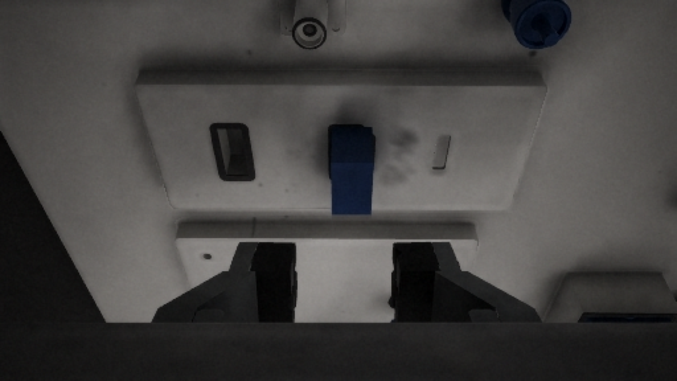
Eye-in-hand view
which is deeper the spot at pixel (184, 200) or the spot at pixel (265, 23)
Answer: spot at pixel (184, 200)
Camera-to-spot at pixel (250, 293) range, in mm? Leave out the unit.
Answer: 126
In terms of distance to the camera, which is greater: the spot at pixel (168, 175) or the spot at pixel (483, 241)?
Answer: spot at pixel (483, 241)
